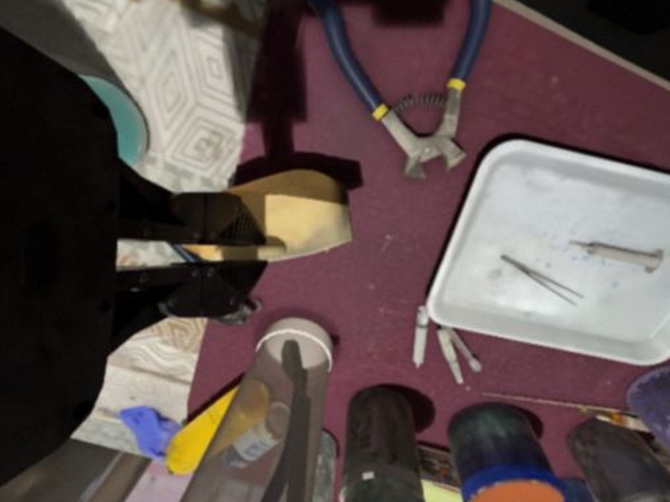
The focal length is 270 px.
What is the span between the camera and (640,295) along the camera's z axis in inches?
11.07

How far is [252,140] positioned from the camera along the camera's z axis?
0.269m

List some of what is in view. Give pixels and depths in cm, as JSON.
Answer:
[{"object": "tall translucent container", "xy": [290, 365], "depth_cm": 29.6}, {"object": "blue container", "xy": [507, 448], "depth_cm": 34.0}]

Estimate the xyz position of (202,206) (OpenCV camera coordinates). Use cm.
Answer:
(-6.0, -2.2, 13.0)

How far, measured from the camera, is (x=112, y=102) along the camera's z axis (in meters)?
0.246

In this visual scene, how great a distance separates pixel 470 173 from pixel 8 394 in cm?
29.7

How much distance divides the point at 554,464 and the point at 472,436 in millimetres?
225

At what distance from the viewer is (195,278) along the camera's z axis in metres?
0.127

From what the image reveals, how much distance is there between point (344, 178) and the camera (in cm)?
27.4

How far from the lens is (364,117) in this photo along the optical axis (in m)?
0.245

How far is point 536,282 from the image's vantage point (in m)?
0.292

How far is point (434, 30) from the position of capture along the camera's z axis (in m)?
0.206

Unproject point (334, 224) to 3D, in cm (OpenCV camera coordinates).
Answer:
(0.2, -2.1, 19.5)

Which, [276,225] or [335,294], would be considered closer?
[276,225]

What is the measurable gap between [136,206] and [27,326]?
0.062 metres

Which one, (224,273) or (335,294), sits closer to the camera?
(224,273)

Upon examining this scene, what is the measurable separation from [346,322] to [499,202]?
0.232 m

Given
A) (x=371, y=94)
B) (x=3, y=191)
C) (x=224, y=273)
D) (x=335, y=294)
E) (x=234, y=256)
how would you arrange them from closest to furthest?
(x=3, y=191)
(x=224, y=273)
(x=234, y=256)
(x=371, y=94)
(x=335, y=294)
